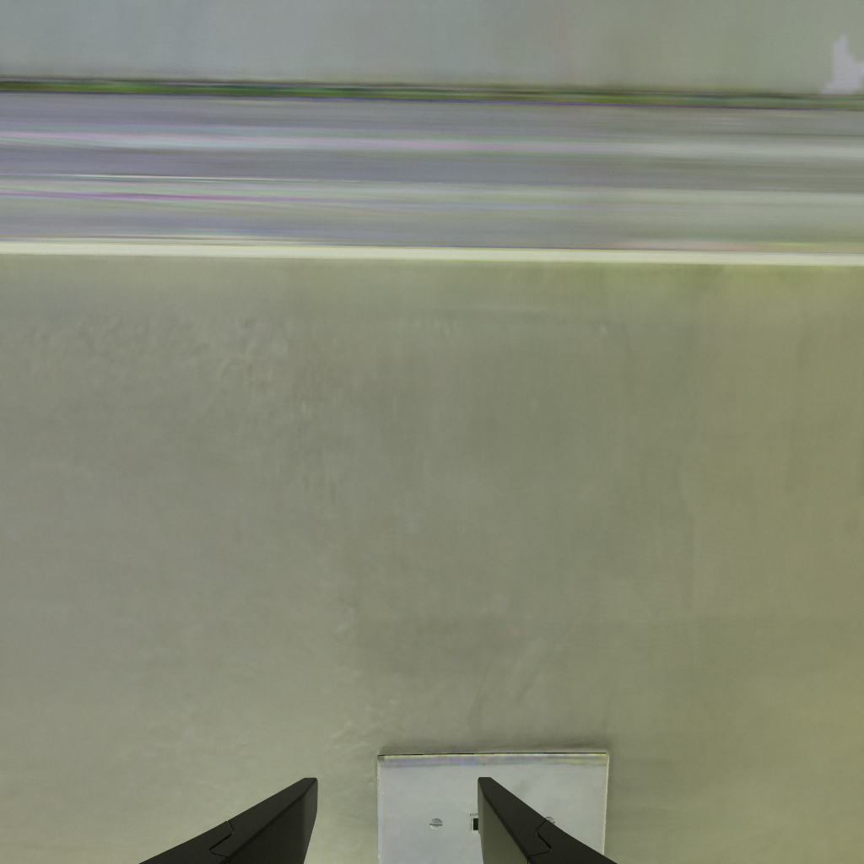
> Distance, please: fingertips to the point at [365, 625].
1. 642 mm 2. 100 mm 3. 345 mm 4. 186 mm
2.
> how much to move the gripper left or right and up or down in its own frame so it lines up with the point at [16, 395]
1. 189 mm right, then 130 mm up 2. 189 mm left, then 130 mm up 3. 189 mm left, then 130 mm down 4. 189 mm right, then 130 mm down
2.
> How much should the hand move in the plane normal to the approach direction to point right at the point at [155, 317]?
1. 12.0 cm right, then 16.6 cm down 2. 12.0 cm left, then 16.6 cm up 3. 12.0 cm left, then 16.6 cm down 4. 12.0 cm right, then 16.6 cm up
2.
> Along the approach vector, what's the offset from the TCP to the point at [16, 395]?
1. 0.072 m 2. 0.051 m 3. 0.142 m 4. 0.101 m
1.
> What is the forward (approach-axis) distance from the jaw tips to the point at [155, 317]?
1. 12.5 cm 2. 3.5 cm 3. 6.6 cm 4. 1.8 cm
3.
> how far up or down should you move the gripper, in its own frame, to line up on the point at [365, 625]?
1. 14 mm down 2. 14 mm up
2.
